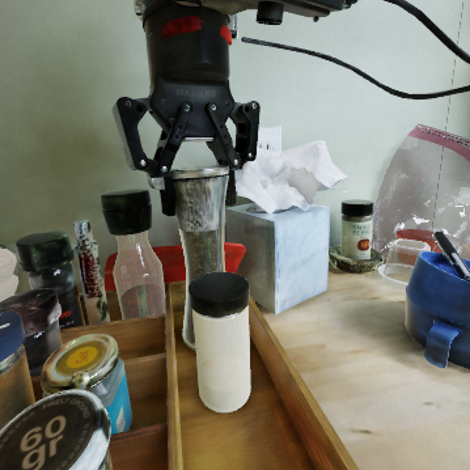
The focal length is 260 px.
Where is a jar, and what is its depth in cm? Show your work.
Position in the image: (215, 385)
Edge pixels: (196, 361), (249, 358)
Apparent span = sqrt((249 - 196)^2 + (361 - 358)^2) = 53 px
True span: about 4.4 cm
Depth = focal length * true span / apparent span = 260 * 4.4 / 53 = 21.6 cm
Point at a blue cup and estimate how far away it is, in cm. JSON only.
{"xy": [436, 287], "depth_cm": 25.9}
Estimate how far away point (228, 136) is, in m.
0.250
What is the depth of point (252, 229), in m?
0.363
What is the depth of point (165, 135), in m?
0.250
